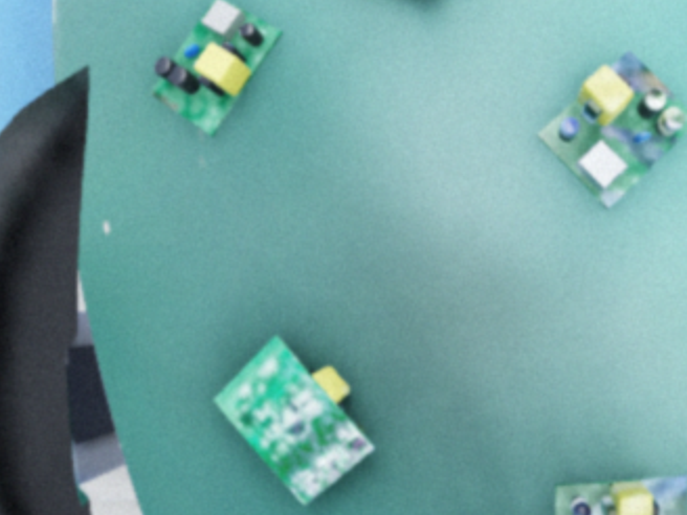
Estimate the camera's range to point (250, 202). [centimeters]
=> 22.5cm
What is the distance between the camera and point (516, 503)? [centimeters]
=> 19.7cm
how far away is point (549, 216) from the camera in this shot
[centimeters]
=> 19.9cm
